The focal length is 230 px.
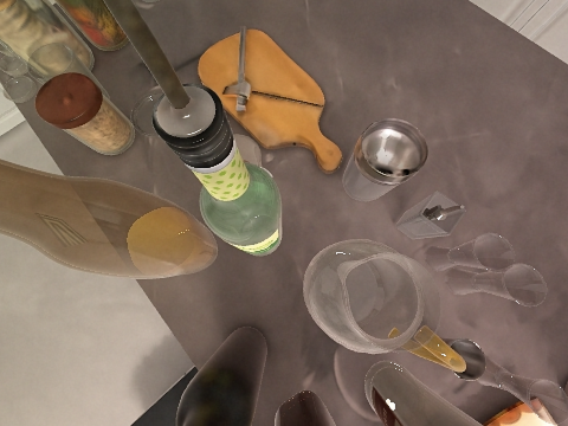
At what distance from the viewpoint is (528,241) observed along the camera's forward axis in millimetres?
392

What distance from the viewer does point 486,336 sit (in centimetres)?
35.6

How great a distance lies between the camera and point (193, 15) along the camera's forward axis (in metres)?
0.517

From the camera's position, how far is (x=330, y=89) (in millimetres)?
467

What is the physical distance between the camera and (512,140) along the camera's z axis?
439mm

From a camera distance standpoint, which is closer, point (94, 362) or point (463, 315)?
point (463, 315)

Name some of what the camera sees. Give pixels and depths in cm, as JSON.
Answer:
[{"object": "light green bottle", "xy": [251, 193], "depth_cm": 16.9}, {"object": "glass jug", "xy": [385, 311], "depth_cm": 33.9}, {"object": "wooden cutting board", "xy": [301, 118], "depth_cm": 43.5}, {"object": "clear jigger", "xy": [495, 251], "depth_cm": 29.9}]

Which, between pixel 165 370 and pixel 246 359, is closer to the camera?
pixel 246 359

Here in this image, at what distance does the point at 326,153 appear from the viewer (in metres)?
0.418

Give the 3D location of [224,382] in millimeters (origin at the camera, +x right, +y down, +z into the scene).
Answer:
(-48, 136, 184)

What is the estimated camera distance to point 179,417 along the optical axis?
174 millimetres

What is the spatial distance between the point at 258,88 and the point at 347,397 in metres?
0.542

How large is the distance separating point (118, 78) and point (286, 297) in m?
0.554

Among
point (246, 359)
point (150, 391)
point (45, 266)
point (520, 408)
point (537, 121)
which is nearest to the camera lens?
point (246, 359)

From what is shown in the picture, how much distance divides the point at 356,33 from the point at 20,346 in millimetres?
1938

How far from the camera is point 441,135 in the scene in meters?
0.441

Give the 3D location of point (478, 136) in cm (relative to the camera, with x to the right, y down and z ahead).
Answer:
(36.2, -14.2, 44.1)
